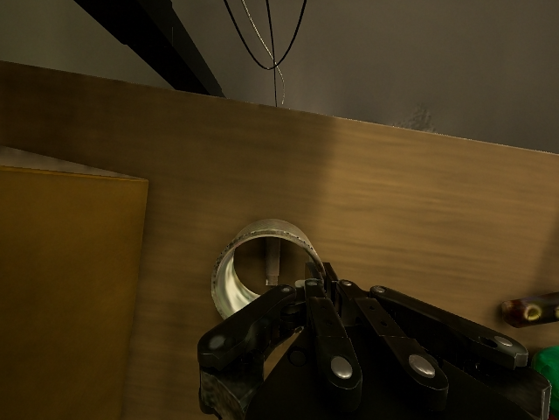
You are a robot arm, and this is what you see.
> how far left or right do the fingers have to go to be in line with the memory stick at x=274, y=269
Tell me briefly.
Best guess: 3.7 cm left.
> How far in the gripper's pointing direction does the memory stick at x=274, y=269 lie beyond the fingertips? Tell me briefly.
About 2.8 cm.
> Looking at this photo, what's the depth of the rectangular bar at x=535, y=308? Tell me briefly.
It's about 18.4 cm away.
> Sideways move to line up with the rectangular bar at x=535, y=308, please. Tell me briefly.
Roughly 22.5 cm right for the rectangular bar at x=535, y=308.
